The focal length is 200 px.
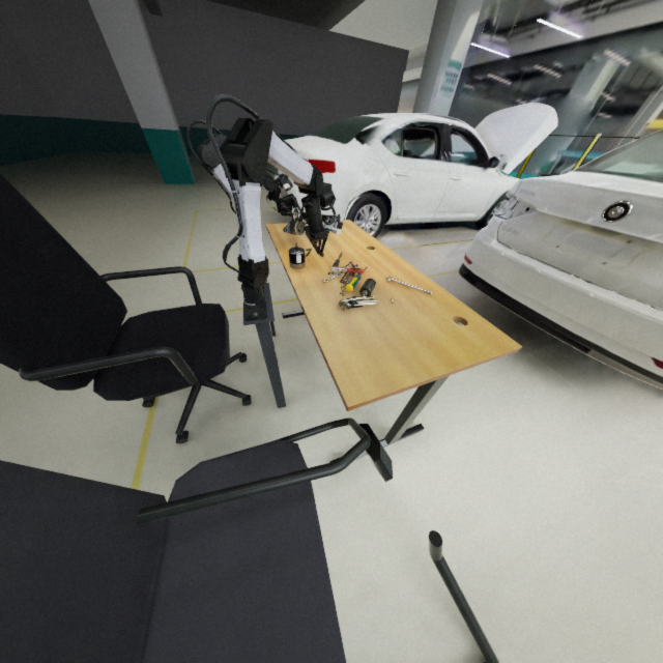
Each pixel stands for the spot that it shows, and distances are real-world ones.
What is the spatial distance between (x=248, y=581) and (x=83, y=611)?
0.276m

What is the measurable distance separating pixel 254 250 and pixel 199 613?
0.845 m

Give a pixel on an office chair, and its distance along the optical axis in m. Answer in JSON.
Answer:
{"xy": [186, 344], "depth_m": 0.942}

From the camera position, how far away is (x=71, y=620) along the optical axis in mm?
319

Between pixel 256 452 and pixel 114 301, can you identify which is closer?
pixel 256 452

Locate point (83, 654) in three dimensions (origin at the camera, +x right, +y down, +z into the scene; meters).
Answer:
(-0.389, 0.506, 0.321)

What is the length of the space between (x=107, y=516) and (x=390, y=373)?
0.663m

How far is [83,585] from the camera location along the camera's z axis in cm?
34.2

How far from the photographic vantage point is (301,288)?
2.651 ft

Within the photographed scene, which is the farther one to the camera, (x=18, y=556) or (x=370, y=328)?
(x=370, y=328)

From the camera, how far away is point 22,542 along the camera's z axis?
292 millimetres

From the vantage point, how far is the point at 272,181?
100.0 cm

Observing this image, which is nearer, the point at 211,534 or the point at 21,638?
the point at 21,638

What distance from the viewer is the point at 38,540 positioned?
1.009 feet

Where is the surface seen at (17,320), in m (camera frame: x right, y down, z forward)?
(-0.884, -0.031, 0.576)

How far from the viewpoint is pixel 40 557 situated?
12.00 inches

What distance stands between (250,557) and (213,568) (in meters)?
0.080

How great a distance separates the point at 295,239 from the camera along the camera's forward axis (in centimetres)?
116.8
